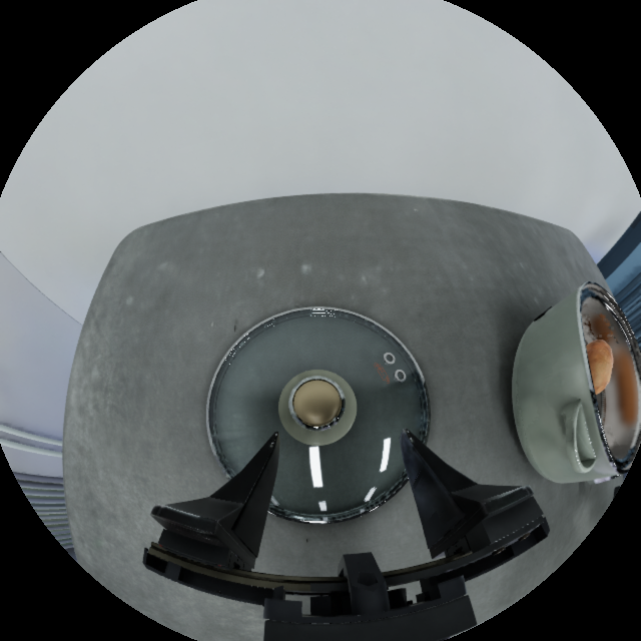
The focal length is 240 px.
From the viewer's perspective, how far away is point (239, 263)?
0.327m

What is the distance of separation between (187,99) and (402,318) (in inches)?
18.21

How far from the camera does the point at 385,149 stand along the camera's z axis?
0.335m

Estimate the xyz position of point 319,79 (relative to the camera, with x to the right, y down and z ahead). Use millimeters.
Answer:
(-1, -355, 219)

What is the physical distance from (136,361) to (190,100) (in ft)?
1.314

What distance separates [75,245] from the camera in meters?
0.374

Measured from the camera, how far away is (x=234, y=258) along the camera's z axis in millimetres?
332

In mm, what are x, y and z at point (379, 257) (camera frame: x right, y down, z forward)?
(85, -91, 330)

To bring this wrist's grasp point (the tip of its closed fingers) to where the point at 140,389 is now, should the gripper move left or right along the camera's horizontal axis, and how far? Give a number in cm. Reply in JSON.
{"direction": "left", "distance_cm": 24.5}

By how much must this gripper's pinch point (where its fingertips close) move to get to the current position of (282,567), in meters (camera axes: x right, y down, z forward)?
(-0.051, 0.185, 0.017)

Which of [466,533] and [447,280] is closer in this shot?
[466,533]

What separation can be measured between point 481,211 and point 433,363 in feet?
1.343

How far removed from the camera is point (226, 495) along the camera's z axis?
0.242 ft

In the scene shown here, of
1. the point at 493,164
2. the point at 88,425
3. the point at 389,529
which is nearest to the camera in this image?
the point at 389,529

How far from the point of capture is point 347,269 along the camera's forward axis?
12.54 inches

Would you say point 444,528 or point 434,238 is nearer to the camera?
point 444,528

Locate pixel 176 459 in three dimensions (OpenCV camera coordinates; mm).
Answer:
(-161, 155, 199)

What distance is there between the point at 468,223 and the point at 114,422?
68.3cm

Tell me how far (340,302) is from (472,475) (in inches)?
10.48

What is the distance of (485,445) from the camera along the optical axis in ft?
0.663

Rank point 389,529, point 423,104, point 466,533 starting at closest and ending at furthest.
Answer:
point 466,533 < point 389,529 < point 423,104

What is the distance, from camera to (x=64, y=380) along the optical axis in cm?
56.0

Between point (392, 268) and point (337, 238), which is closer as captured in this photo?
point (392, 268)

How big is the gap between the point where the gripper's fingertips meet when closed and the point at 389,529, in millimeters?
159

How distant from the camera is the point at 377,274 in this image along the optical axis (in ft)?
1.032

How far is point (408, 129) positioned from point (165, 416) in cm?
55.9

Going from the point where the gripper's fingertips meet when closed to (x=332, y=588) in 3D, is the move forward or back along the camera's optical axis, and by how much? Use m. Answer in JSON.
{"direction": "back", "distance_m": 0.090}
